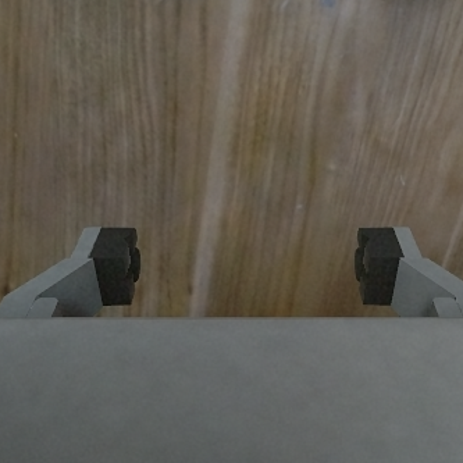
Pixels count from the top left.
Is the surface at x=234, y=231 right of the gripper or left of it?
Left.
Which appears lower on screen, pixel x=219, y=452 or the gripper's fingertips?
Pixel x=219, y=452.
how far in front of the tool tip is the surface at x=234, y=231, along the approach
17.0 centimetres.
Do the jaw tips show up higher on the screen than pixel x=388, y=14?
No.
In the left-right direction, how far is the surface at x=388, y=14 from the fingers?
8.2 centimetres to the right.
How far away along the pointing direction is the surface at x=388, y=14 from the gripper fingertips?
19.3 centimetres.
